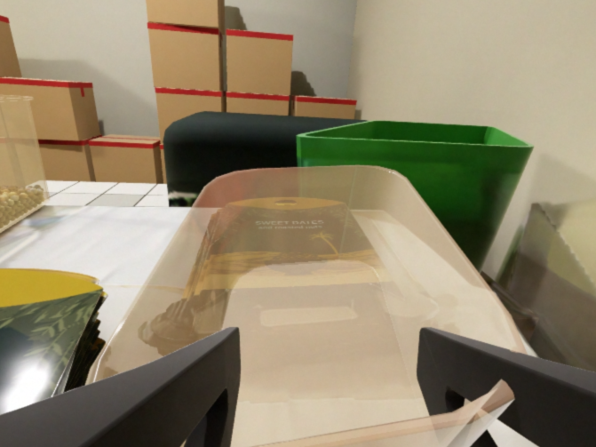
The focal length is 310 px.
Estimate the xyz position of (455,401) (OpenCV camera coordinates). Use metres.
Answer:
(0.032, 0.036, 0.066)

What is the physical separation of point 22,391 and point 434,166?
1.895 feet

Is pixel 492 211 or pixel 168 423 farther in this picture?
pixel 492 211

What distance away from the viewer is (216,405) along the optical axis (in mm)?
65

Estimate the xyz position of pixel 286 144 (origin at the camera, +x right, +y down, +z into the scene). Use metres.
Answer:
(-0.039, -0.269, 1.038)

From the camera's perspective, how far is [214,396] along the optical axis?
56mm

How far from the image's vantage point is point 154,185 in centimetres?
185.0

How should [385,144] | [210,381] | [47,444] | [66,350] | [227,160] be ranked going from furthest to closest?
[227,160], [385,144], [66,350], [210,381], [47,444]

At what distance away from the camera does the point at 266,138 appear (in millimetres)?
1027

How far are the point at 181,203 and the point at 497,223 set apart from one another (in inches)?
36.31

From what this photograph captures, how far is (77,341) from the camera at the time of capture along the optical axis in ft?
0.534

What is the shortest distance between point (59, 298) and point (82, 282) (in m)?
0.017

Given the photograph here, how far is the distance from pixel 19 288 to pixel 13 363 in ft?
0.199

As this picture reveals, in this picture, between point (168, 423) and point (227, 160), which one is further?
point (227, 160)

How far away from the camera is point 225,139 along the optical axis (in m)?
1.011

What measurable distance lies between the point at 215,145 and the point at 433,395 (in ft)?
3.377

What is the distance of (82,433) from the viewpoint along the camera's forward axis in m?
0.026

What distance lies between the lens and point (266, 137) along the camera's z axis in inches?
40.45

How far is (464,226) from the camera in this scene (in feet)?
2.029

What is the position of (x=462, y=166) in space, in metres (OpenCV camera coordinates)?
(0.293, -0.104, 0.559)

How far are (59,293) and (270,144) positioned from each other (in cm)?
89.9

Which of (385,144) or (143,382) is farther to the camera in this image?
(385,144)

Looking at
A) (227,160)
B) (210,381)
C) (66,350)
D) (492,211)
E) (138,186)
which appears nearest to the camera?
(210,381)
